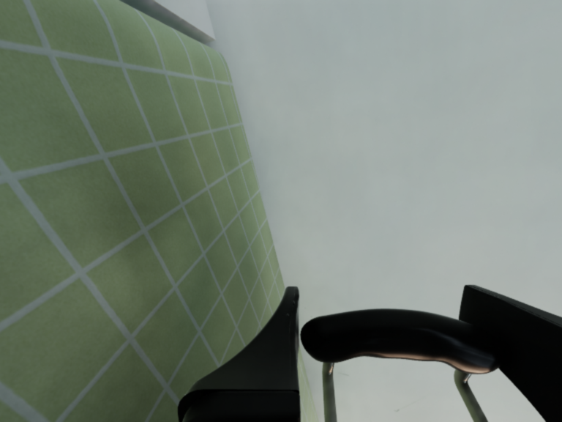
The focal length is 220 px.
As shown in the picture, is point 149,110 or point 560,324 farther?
point 149,110

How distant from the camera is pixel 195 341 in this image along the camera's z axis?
173 mm

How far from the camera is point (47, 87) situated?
0.103m

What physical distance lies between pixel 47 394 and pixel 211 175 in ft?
0.554

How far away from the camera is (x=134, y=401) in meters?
0.124

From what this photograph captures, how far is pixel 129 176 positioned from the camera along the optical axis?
0.136 meters

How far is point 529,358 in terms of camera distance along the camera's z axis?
7.7 centimetres

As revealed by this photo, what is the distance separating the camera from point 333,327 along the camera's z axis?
0.287ft

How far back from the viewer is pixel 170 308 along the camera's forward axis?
0.505ft

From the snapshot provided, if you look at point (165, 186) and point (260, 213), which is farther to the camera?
point (260, 213)

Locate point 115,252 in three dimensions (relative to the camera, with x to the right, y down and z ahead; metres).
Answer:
(-0.091, 0.023, 0.124)

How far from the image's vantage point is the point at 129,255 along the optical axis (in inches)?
5.13

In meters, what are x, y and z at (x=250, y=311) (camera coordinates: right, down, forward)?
(-0.037, 0.120, 0.265)

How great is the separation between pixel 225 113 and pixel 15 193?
8.01 inches

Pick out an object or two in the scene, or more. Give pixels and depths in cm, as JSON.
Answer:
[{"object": "silver pot", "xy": [421, 329], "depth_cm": 8.1}]

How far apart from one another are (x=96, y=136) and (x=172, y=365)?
149mm

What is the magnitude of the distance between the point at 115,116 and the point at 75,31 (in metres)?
0.040

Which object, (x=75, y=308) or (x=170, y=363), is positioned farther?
(x=170, y=363)
